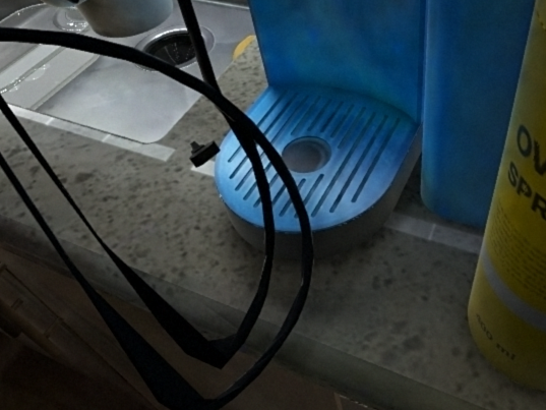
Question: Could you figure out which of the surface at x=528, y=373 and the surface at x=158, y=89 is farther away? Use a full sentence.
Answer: Ranking the surface at x=528, y=373 and the surface at x=158, y=89 by depth, the farther comes out as the surface at x=158, y=89.

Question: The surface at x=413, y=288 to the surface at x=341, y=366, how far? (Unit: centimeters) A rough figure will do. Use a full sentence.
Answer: Measured point to point, the surface at x=413, y=288 and the surface at x=341, y=366 are 5cm apart.

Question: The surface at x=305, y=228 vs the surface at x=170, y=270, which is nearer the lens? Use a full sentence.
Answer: In the comparison between the surface at x=305, y=228 and the surface at x=170, y=270, the closer to the camera is the surface at x=305, y=228.

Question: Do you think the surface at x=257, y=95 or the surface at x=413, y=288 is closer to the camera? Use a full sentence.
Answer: Between the surface at x=257, y=95 and the surface at x=413, y=288, the one that comes first in depth is the surface at x=413, y=288.

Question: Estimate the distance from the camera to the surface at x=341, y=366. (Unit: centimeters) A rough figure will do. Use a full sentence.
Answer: Relative to the camera, the surface at x=341, y=366 sits at a depth of 25cm.

